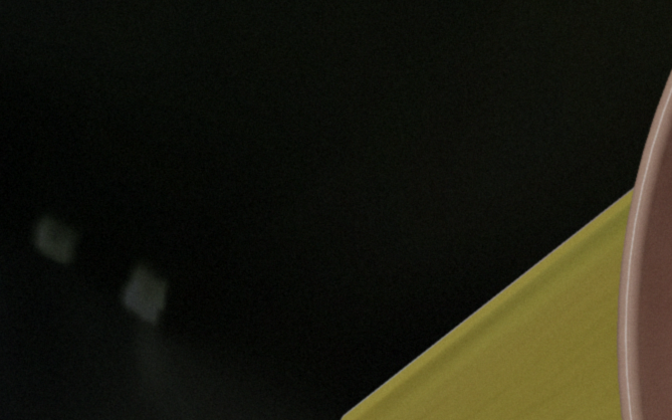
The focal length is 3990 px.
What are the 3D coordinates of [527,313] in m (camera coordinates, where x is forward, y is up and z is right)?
(1.046, -0.027, 0.050)

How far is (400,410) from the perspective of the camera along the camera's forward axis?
1071mm

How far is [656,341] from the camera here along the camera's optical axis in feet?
1.852

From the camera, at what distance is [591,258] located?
1034 millimetres

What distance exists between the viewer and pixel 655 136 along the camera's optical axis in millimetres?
571

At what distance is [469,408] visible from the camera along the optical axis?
3.444 ft

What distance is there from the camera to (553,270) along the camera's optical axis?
41.10 inches

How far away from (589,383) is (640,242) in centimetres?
45.5

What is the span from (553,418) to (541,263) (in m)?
0.047

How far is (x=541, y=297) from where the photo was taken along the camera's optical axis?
1.044 meters

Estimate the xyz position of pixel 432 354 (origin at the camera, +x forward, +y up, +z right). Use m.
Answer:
(1.070, -0.039, 0.026)

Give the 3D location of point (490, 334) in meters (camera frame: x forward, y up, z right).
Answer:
(1.054, -0.033, 0.041)

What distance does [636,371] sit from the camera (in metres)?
0.557

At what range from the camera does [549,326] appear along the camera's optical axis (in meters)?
1.037

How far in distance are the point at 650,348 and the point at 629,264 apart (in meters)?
0.012

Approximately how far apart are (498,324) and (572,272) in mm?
28
